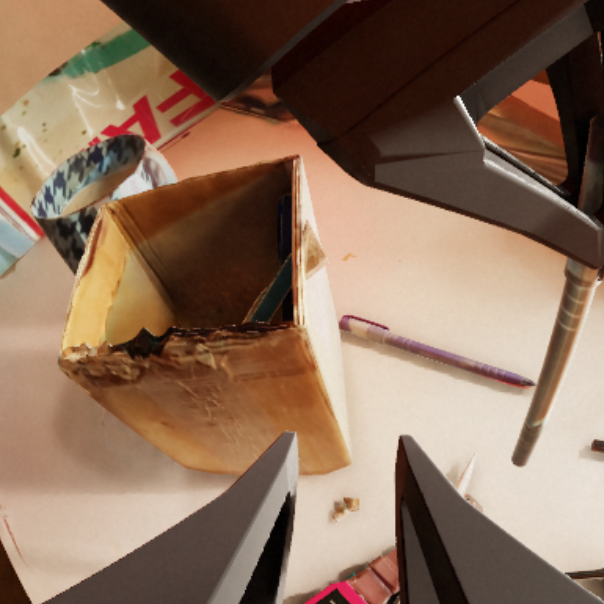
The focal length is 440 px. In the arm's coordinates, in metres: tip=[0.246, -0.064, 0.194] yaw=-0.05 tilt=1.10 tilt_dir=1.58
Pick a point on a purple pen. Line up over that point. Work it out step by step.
Purple pen: at (443, 355)
Going straight down, the gripper lands at: (380, 538)
Error right in the picture ~ 0.048 m
Error up in the picture ~ 0.130 m
Picture right, in the arm's axes = (cos(yaw), sin(yaw)) = (cos(-0.05), sin(-0.05)) = (0.999, -0.050)
Picture up, in the arm's axes = (-sin(yaw), cos(yaw)) = (0.050, 0.999)
Move = error right * picture right + error up * picture up = 0.048 * (0.999, -0.050) + 0.130 * (0.050, 0.999) = (0.054, 0.127) m
Goal = tip + move = (0.246, -0.064) + (0.054, 0.127) = (0.300, 0.063) m
Length of the move = sqrt(0.054**2 + 0.127**2) = 0.138 m
Lined up to begin with (within 0.02 m)? 0.138 >= 0.02, so no
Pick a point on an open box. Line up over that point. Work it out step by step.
Open box: at (200, 278)
Going straight down, the gripper lands at: (380, 538)
Error right in the picture ~ -0.115 m
Error up in the picture ~ 0.147 m
Picture right, in the arm's axes = (cos(yaw), sin(yaw)) = (cos(-0.05), sin(-0.05)) = (0.999, -0.050)
Picture up, in the arm's axes = (-sin(yaw), cos(yaw)) = (0.050, 0.999)
Move = error right * picture right + error up * picture up = -0.115 * (0.999, -0.050) + 0.147 * (0.050, 0.999) = (-0.108, 0.153) m
Goal = tip + move = (0.246, -0.064) + (-0.108, 0.153) = (0.138, 0.089) m
Length of the move = sqrt((-0.108)**2 + 0.153**2) = 0.187 m
Lined up to begin with (within 0.02 m)? 0.187 >= 0.02, so no
